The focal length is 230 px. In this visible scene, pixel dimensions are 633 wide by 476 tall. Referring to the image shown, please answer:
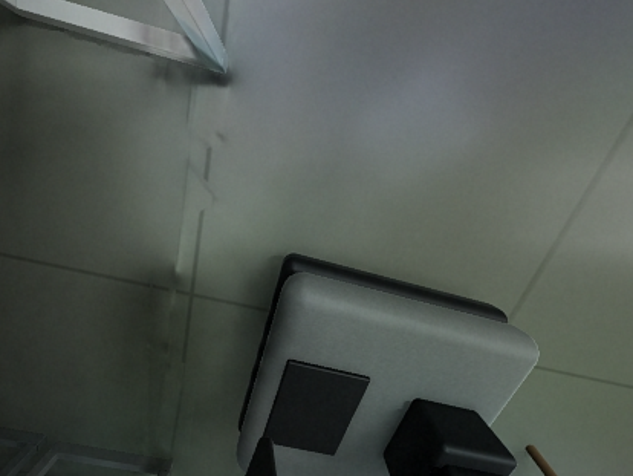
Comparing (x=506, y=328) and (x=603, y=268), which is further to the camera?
(x=603, y=268)

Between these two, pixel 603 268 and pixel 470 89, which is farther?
pixel 603 268

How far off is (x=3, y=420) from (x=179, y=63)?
1124 millimetres

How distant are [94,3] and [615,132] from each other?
3.319 feet

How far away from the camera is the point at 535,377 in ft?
2.301

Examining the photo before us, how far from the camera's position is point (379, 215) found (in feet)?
1.752

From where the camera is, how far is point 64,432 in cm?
54.5

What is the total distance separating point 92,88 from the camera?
1.308ft

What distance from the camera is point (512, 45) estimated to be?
1.638 feet

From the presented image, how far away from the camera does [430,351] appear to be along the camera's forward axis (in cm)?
39.4

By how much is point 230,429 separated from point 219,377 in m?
0.204

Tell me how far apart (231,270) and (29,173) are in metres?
0.466

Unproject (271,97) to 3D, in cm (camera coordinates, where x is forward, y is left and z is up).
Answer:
(45.2, 9.8, 26.5)

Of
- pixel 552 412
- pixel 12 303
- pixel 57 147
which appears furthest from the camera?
pixel 552 412

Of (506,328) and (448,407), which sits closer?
(448,407)

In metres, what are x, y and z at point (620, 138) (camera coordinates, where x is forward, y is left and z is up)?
(0.569, -0.590, 0.189)

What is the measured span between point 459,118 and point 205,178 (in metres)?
0.524

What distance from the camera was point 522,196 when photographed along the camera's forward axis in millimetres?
570

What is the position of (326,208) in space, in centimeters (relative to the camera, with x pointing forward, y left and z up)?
(51.4, -0.9, 5.8)

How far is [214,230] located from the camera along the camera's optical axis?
48.7 cm

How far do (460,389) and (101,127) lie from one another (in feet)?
2.761

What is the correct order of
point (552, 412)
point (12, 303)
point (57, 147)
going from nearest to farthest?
point (57, 147) < point (12, 303) < point (552, 412)

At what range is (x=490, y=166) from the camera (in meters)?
0.544
